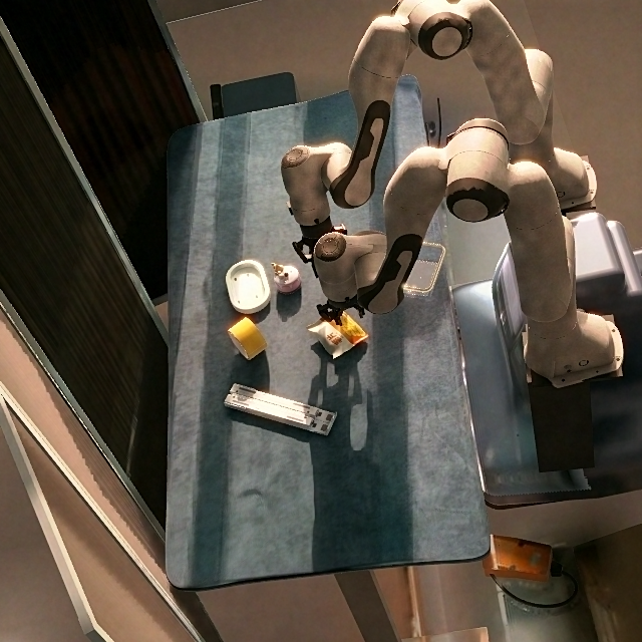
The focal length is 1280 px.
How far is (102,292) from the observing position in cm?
313.3

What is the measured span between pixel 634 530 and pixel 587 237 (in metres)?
0.869

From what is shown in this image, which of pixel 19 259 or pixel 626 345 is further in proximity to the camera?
pixel 626 345

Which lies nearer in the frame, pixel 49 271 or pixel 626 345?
pixel 49 271

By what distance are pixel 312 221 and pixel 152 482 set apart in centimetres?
91.8

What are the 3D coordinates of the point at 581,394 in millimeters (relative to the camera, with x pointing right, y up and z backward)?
(605, -171, -2965)

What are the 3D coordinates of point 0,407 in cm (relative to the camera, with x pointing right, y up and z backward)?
(-49.1, -13.3, -195.3)

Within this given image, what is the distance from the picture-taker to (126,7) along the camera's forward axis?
10.787 ft

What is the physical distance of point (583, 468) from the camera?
3.278 metres

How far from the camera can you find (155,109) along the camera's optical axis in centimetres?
357.7

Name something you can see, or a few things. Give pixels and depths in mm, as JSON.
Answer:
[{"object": "white oval tray", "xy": [245, 279], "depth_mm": 3256}, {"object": "yellow tape roll", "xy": [241, 333], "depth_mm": 3058}, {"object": "white folded stand", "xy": [308, 420], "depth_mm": 2959}, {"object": "orange box", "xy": [503, 557], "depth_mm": 3428}]

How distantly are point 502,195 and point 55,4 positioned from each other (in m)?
1.406

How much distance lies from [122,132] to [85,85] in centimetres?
20.9

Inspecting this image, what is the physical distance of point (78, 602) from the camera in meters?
1.735

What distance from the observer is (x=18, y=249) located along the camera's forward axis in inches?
106.34

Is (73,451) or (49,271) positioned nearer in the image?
(73,451)

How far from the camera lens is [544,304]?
8.501ft

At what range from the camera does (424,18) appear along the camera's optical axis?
8.917ft
